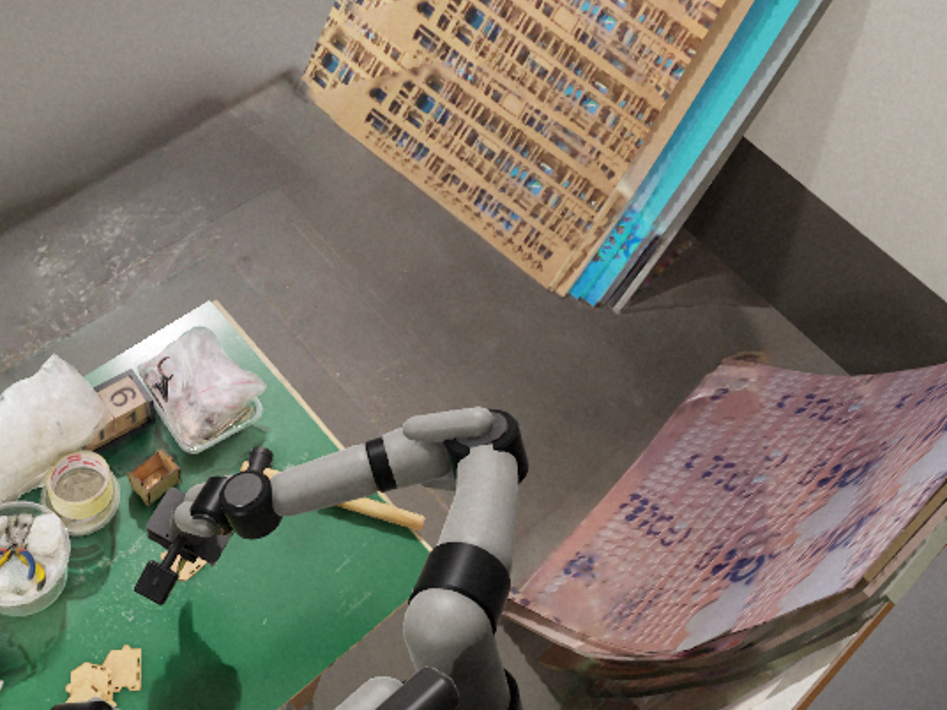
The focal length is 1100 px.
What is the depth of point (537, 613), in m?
2.347
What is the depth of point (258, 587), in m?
1.578
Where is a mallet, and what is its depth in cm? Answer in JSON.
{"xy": [396, 516], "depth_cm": 164.0}
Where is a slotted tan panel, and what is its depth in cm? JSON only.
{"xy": [129, 661], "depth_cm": 149.4}
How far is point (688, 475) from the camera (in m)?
2.587
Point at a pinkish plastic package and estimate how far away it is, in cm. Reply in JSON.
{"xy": [218, 403], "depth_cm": 164.4}
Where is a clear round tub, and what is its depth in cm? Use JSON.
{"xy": [59, 583], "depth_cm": 150.0}
